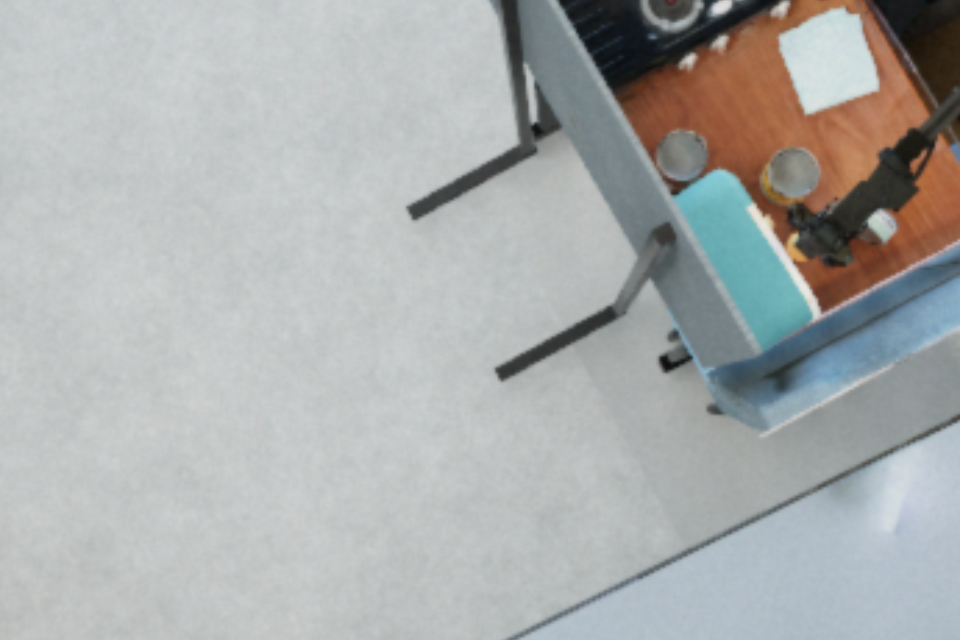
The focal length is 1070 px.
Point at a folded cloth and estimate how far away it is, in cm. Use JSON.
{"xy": [816, 54], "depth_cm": 144.3}
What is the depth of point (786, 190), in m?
1.39
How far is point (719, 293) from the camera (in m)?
1.13
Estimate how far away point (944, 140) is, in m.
1.43
